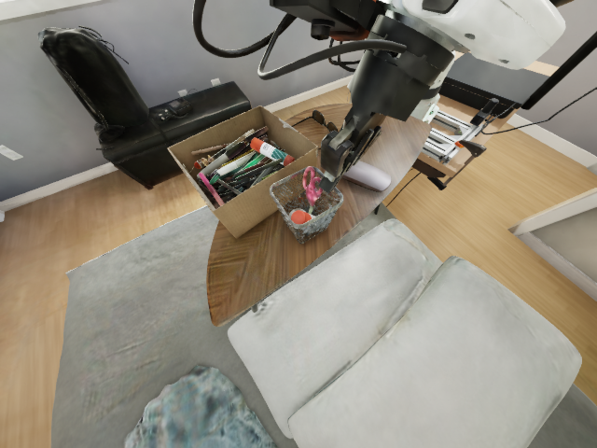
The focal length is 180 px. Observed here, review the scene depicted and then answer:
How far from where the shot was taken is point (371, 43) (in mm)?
112

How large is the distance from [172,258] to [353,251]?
33.81 inches

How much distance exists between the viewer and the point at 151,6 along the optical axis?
47.15 inches

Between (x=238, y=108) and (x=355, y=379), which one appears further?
(x=238, y=108)

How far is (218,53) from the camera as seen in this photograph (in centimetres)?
15.2

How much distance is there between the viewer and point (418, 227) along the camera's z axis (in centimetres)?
142.3

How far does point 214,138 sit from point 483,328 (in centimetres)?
81.4

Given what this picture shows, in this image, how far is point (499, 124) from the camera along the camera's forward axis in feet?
2.671

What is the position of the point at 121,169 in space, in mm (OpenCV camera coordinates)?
(-1417, -437, 1432)

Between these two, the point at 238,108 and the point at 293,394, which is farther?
the point at 238,108

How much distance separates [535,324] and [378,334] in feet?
1.291

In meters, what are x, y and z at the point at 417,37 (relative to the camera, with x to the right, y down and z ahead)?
(0.087, -0.137, 0.131)

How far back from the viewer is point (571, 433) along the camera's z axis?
568mm

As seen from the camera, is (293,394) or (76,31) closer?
(293,394)

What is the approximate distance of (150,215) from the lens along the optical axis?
1564 millimetres

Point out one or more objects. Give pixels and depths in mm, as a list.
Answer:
- spectacle case [366,174]: 429 mm
- pink scissors [312,193]: 318 mm

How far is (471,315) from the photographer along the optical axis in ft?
1.556

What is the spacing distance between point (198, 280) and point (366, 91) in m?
0.914
